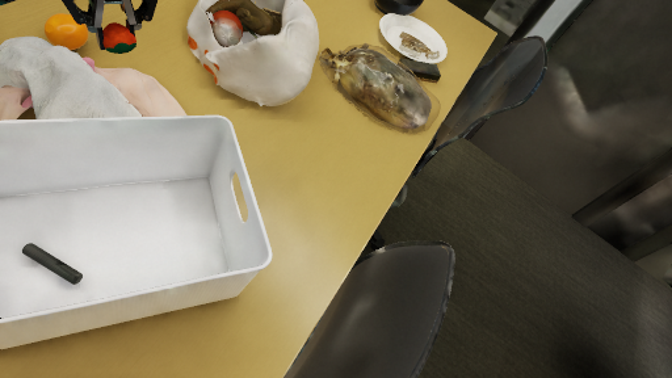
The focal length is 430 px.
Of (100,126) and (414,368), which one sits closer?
(414,368)

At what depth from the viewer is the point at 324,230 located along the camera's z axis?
85.9 centimetres

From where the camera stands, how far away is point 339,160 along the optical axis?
3.209 ft

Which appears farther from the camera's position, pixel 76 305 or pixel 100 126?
pixel 100 126

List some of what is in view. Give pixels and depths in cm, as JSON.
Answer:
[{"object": "white plate", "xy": [415, 26], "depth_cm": 141.1}, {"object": "red tomato", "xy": [117, 45], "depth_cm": 65.6}]

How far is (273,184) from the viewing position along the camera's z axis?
0.881 metres

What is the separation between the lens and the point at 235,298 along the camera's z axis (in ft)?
2.372

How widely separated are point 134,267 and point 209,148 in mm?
234

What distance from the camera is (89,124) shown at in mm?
638

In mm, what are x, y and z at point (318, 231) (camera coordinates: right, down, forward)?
(-35, 84, 852)

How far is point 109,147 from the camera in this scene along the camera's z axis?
688 millimetres

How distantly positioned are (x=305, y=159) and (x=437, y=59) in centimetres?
62.5

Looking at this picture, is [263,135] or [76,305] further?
[263,135]

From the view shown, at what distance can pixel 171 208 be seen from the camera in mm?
775

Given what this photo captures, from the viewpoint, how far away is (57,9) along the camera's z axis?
0.953 meters

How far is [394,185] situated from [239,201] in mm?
358

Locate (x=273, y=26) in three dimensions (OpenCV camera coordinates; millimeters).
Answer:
(-158, -411, 1096)

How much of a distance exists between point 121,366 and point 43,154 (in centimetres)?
33.5
